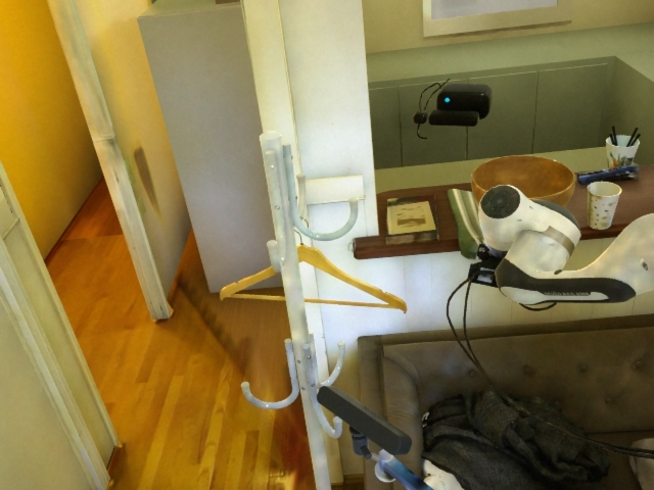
Length of the straight line joining the wooden clothes hanger at <318, 259> and the point at <84, 487>? No need to be exact. Answer in a sentence.
Answer: Measured in 3D, the distance from the wooden clothes hanger at <318, 259> to the point at <84, 487> is 1.6 m.
The point at <275, 386> — depth? No need to be exact. Answer in a sentence.
Answer: Judging by eye, the point at <275, 386> is 2.8 m from the camera.
Guess how far the white coat rack at <293, 290> is from the lens. No need to be exact. Answer in a sentence.
Answer: The distance between the lens and the white coat rack at <293, 290> is 1.3 m.
For this image, determine the depth of the wooden clothes hanger at <318, 259>. No need to be exact. Answer in a sentence.
Answer: The camera sees the wooden clothes hanger at <318, 259> at a depth of 1.3 m.
Find the depth of the point at <323, 444>. No need to be exact. Answer in a sentence.
Answer: The distance from the camera to the point at <323, 444> is 1.5 m.
